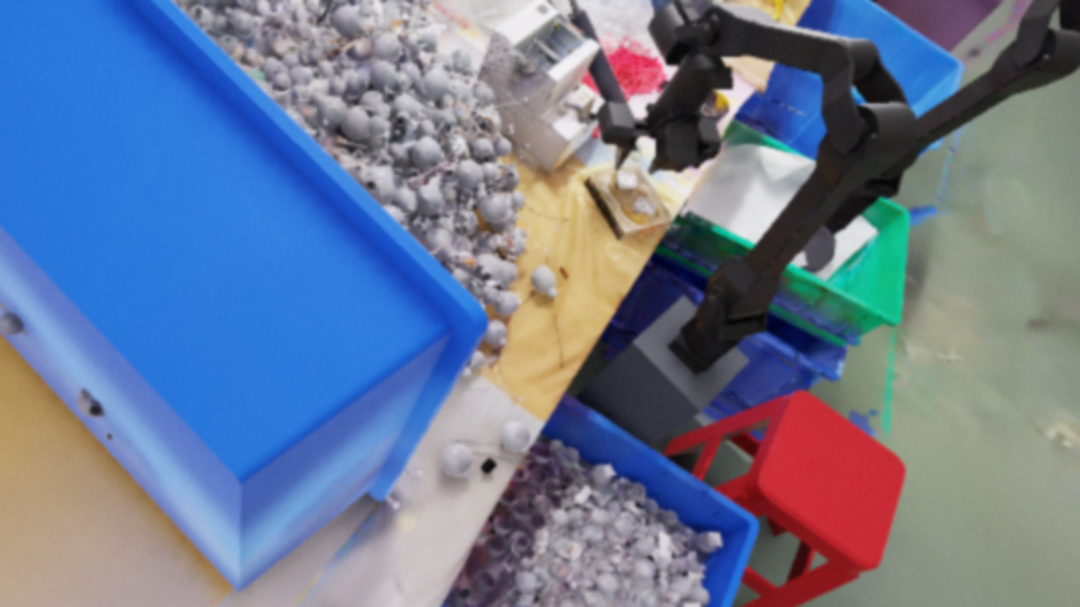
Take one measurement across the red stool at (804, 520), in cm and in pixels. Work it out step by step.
Real size: about 39.7 cm
Opposite edges: (759, 404), (832, 590)
Size in the image = sqrt((832 - 759)^2 + (590 - 404)^2) = 200 px
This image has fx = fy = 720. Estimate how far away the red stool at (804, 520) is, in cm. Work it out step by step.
Distance = focal length * real size / size in the image = 720 * 39.7 / 200 = 142.9 cm
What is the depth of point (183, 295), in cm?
46.1
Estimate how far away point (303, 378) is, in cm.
46.0
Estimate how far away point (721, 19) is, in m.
0.874
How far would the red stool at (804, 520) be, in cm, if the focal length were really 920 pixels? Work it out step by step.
Distance = focal length * real size / size in the image = 920 * 39.7 / 200 = 182.6 cm
